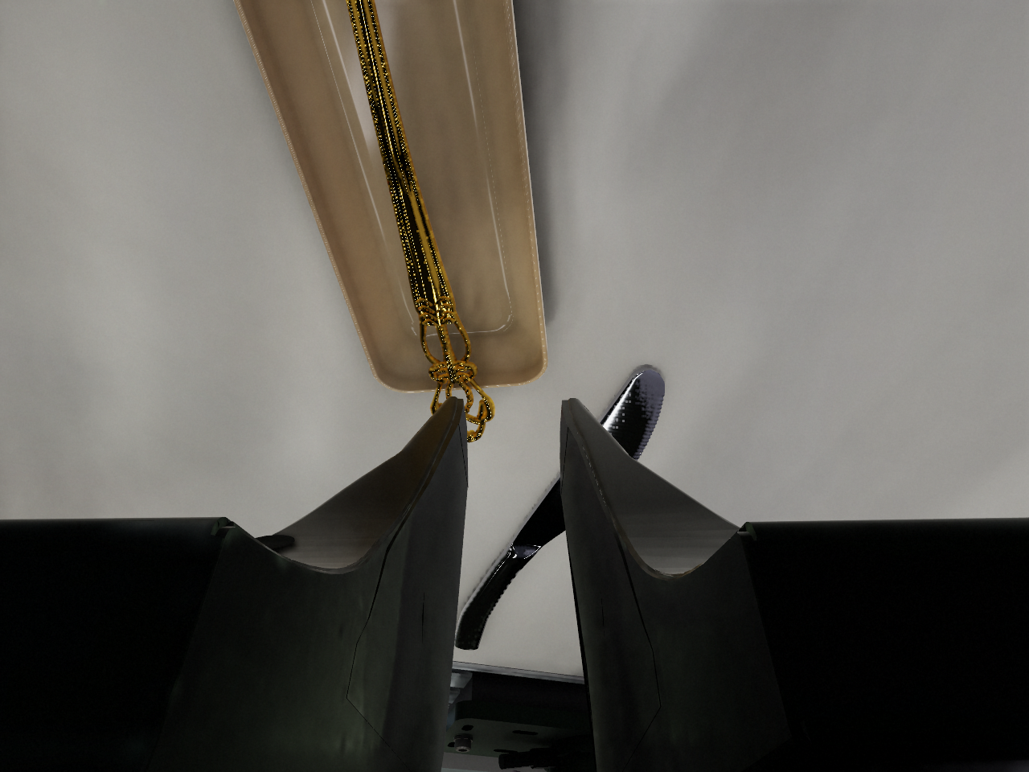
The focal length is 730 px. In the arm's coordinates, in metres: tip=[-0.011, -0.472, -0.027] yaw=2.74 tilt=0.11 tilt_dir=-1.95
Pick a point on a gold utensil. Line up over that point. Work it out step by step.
Gold utensil: at (428, 298)
Spot straight below the gripper: (510, 213)
Gap right in the image ≈ -0.021 m
Gap up in the image ≈ -0.013 m
Image right, in the arm's axes = (cos(yaw), sin(yaw)) = (cos(2.74), sin(2.74)) = (-0.920, 0.391)
Image up, in the arm's axes = (-sin(yaw), cos(yaw)) = (-0.391, -0.920)
Move = gap right × image right + gap up × image up = -0.021 × (-0.920, 0.391) + (-0.013) × (-0.391, -0.920) = (0.024, 0.004) m
Target = tip + move = (-0.011, -0.472) + (0.024, 0.004) = (0.013, -0.468) m
Distance to move = √(0.024² + 0.004²) = 0.024 m
Lined up to begin with (within 0.02 m)? 0.024 ≥ 0.02, so no
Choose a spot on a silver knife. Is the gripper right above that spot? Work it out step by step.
Silver knife: at (540, 524)
Spot straight below the gripper: (510, 213)
Gap right in the image ≈ 0.008 m
Gap up in the image ≈ -0.155 m
Image right, in the arm's axes = (cos(yaw), sin(yaw)) = (cos(2.74), sin(2.74)) = (-0.920, 0.391)
Image up, in the arm's axes = (-sin(yaw), cos(yaw)) = (-0.391, -0.920)
Move = gap right × image right + gap up × image up = 0.008 × (-0.920, 0.391) + (-0.155) × (-0.391, -0.920) = (0.053, 0.146) m
Target = tip + move = (-0.011, -0.472) + (0.053, 0.146) = (0.042, -0.326) m
Distance to move = √(0.053² + 0.146²) = 0.155 m
Lined up (within 0.02 m)? 0.155 ≥ 0.02, so no
